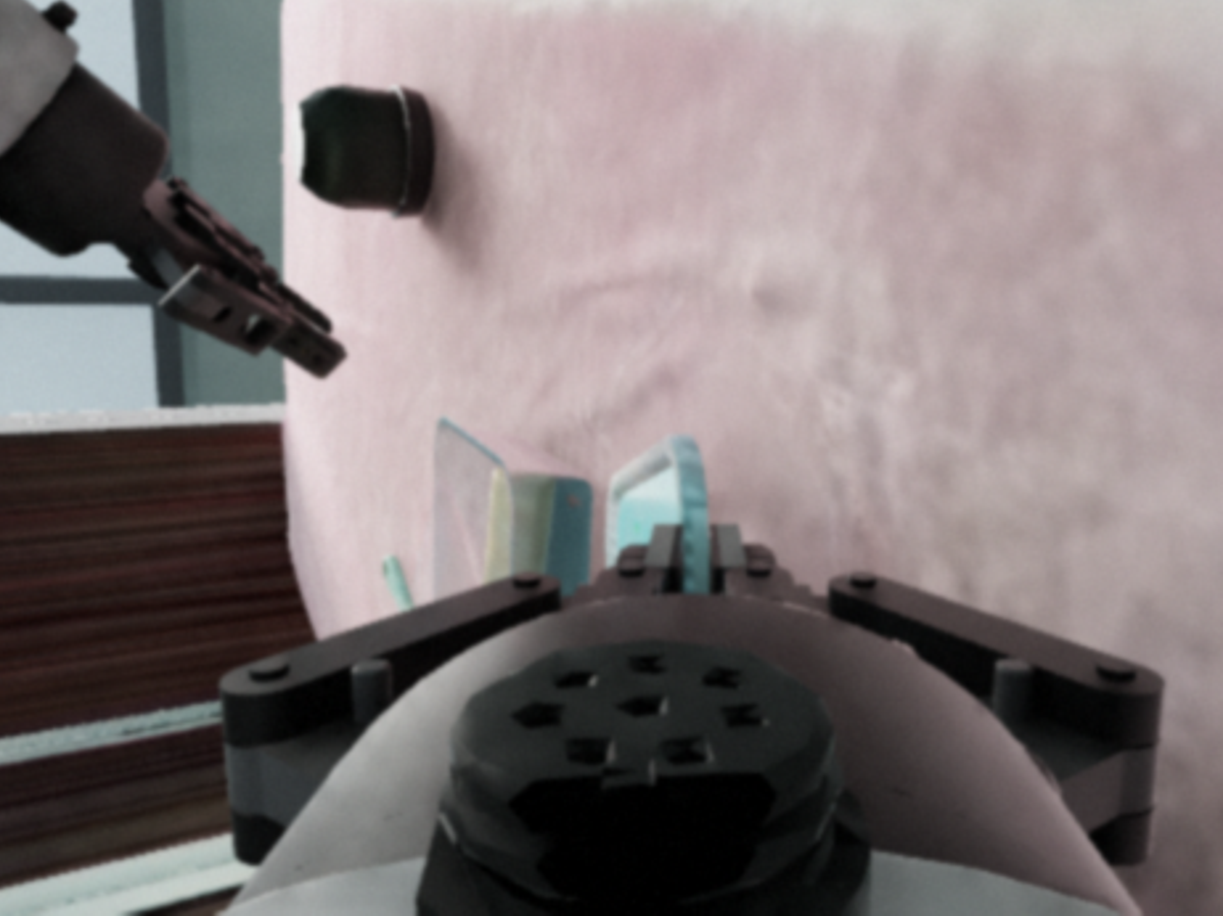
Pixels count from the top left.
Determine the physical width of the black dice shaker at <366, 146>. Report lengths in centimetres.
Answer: Probably around 7.4 centimetres.
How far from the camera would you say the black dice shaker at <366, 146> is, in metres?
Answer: About 0.547 metres from the camera.
